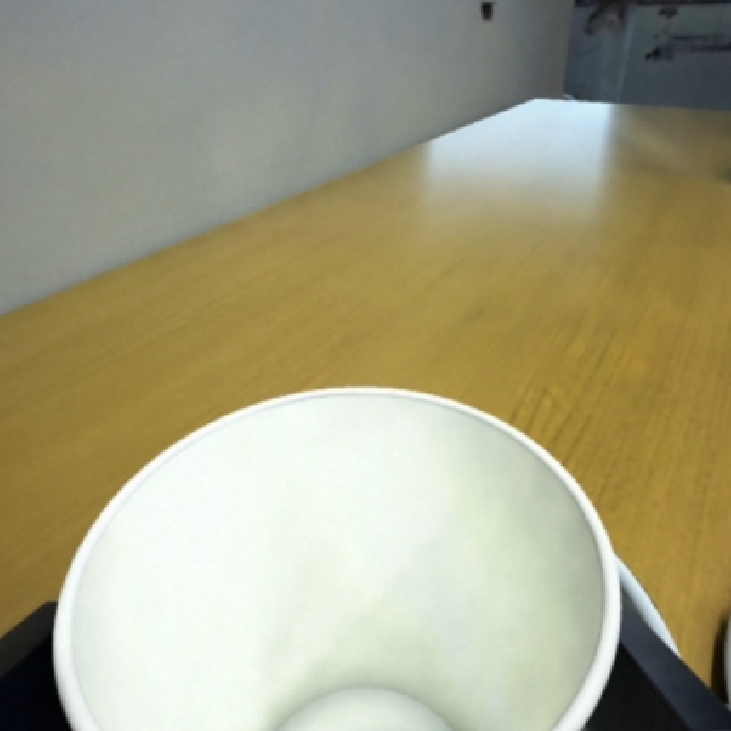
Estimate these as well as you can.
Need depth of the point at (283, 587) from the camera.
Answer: 15.6 centimetres.
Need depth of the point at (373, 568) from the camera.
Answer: 16.0 centimetres.
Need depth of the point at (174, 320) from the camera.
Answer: 60.1 centimetres.
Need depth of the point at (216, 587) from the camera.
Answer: 13.9 centimetres.
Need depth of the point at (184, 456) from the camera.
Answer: 12.3 centimetres.
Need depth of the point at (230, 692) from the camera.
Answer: 15.0 centimetres.
